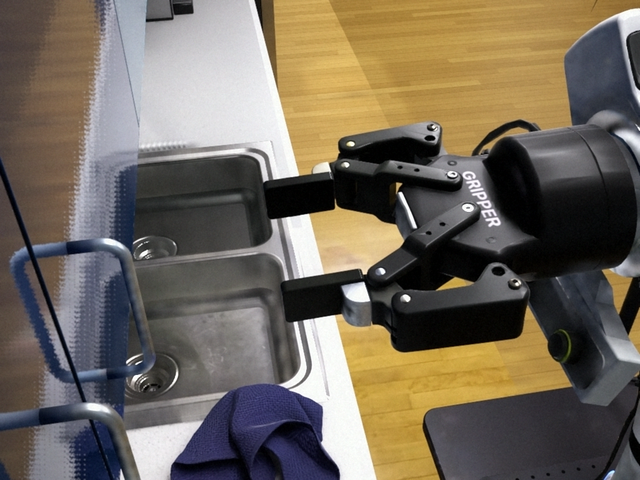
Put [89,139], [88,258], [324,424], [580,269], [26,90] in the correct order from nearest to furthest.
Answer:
[26,90]
[580,269]
[88,258]
[89,139]
[324,424]

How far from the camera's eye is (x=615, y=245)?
1.093ft

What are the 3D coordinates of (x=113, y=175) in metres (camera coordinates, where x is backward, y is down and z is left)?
(-0.543, -0.049, 0.159)

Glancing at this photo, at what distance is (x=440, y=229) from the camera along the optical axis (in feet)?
1.06

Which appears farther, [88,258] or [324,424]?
[324,424]

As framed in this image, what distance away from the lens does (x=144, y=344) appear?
16.40 inches

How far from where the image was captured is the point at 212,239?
1710 mm

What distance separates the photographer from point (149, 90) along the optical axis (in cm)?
203.1

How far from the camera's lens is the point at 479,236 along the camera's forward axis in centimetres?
32.8

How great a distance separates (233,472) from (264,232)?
0.72 m

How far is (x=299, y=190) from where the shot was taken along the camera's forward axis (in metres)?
0.37

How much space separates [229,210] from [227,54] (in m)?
0.66

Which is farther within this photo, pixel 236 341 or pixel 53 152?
pixel 236 341

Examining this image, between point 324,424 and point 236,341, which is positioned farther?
point 236,341

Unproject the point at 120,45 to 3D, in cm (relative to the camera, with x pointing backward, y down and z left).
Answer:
(-67.9, -18.8, 19.2)

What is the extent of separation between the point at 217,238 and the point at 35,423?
4.727 ft

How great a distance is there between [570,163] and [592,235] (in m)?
0.04

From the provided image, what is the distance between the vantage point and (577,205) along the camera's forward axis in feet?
1.06

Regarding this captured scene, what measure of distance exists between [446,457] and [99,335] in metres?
0.85

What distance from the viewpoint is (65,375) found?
13.16 inches

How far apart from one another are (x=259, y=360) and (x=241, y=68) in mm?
1054

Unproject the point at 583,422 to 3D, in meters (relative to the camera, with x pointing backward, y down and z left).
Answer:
(-1.191, 0.309, -0.446)

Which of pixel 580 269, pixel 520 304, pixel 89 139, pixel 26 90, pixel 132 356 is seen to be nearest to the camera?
pixel 520 304
